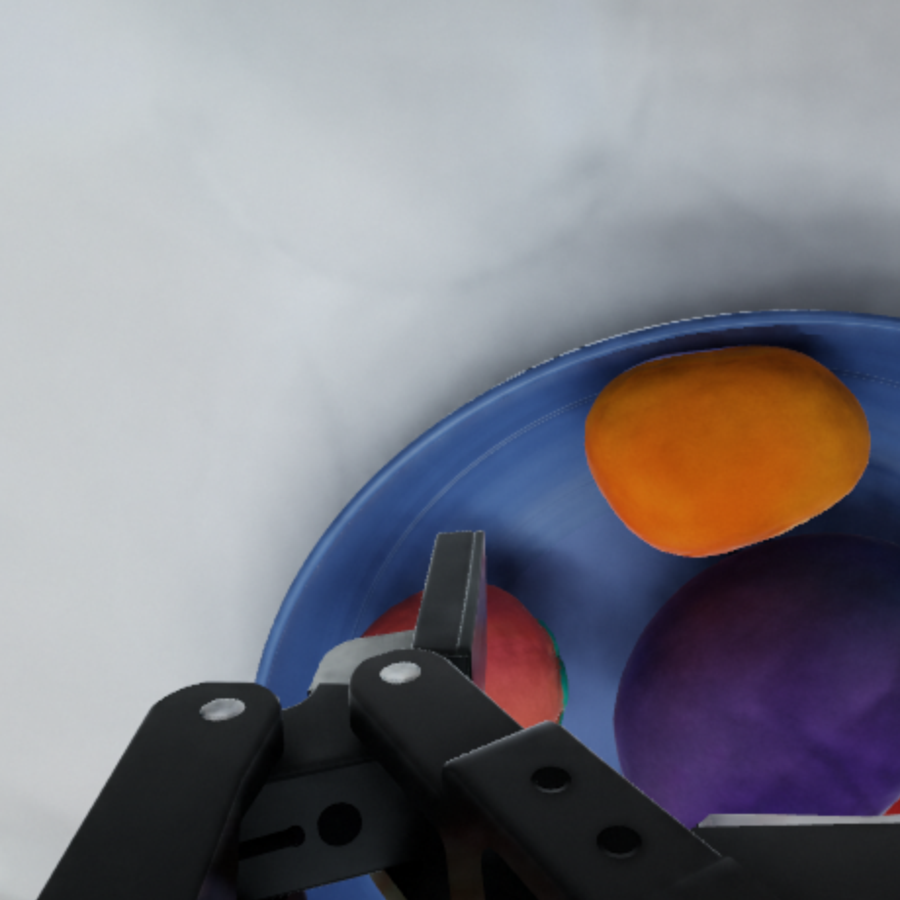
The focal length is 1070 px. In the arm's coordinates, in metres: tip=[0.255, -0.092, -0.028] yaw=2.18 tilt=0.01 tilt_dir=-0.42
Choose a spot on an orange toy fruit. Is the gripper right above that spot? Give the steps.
Orange toy fruit: at (719, 488)
Going straight down, the gripper lands at: (698, 443)
Offset right in the picture ~ 0.004 m
Offset up in the picture ~ -0.009 m
Picture right, in the arm's axes = (cos(yaw), sin(yaw)) = (cos(2.18), sin(2.18)) = (-0.572, 0.820)
Picture up, in the arm's axes = (-sin(yaw), cos(yaw)) = (-0.820, -0.572)
Move = offset right * picture right + offset up * picture up = 0.004 * (-0.572, 0.820) + (-0.009) * (-0.820, -0.572) = (0.005, 0.008) m
Target = tip + move = (0.255, -0.092) + (0.005, 0.008) = (0.260, -0.084) m
Distance to move = sqrt(0.005**2 + 0.008**2) = 0.009 m
Lined up (within 0.02 m)? 0.009 < 0.02, so yes
